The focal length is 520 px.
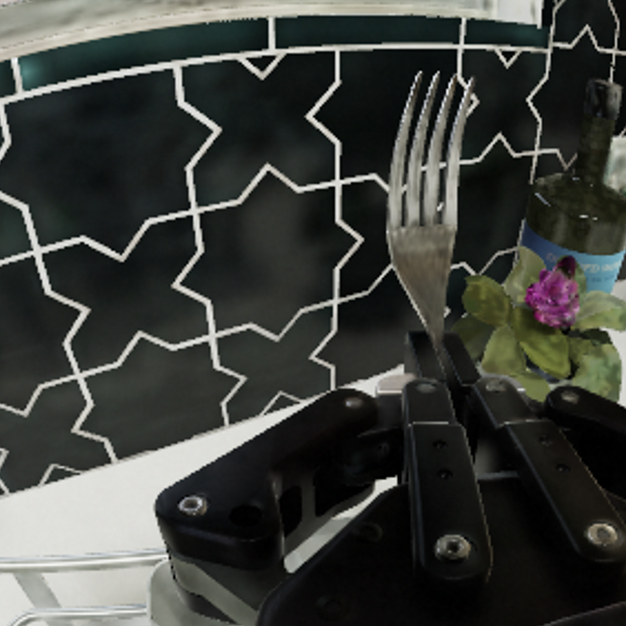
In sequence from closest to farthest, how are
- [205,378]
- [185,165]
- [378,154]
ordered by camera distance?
1. [185,165]
2. [378,154]
3. [205,378]

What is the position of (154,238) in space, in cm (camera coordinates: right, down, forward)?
(-10.6, -5.0, 33.3)

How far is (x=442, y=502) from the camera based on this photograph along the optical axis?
7.8cm

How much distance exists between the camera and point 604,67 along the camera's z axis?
0.425m

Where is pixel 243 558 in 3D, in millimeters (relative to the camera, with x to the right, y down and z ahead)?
(-12, 40, 78)

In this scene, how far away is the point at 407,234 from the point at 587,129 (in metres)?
0.325

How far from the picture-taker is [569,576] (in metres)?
0.068

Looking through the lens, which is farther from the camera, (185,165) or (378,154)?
(378,154)

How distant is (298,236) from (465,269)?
18.9 centimetres

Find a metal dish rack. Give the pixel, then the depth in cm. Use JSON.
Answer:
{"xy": [38, 596], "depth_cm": 22.2}

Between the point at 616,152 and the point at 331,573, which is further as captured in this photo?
the point at 616,152

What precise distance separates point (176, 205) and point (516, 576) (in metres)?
0.307

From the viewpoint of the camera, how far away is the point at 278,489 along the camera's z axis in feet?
0.316

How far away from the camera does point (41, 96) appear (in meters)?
0.252

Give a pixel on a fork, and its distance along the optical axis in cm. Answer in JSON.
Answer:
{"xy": [425, 258], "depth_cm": 15.7}

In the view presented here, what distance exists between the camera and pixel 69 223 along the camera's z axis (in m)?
0.300

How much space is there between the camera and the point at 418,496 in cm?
8.0

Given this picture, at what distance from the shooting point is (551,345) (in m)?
0.311

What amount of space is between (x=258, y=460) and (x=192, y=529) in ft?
0.071
